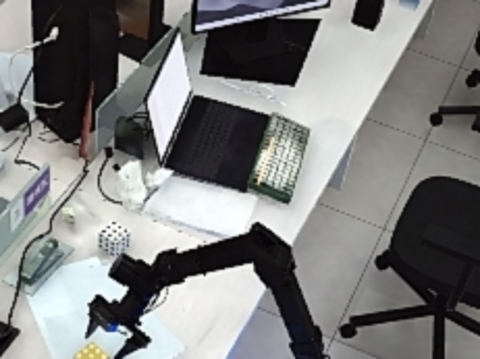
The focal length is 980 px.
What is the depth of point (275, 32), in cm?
319.7
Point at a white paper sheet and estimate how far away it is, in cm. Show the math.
Pixel: (57, 291)
Edge pixels: (25, 294), (74, 313)
Apparent span = sqrt((74 - 25)^2 + (313 - 294)^2) = 53 px
Physical span: about 13.0 cm
Depth = focal length * physical span / apparent span = 980 * 13.0 / 53 = 240.4 cm
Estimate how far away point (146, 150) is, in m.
2.746
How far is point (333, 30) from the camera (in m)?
3.276
